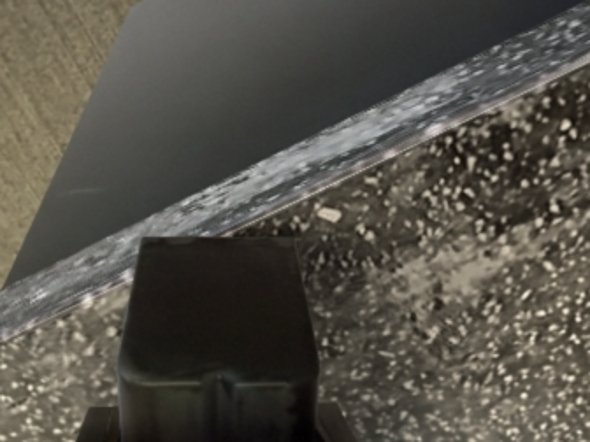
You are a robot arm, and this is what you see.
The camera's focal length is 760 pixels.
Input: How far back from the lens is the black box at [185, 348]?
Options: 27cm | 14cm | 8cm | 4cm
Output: 14cm
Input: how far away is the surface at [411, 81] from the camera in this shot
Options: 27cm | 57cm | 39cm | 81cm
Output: 27cm
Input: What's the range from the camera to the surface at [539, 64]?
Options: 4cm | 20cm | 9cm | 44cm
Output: 20cm
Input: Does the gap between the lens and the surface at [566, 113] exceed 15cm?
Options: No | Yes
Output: Yes
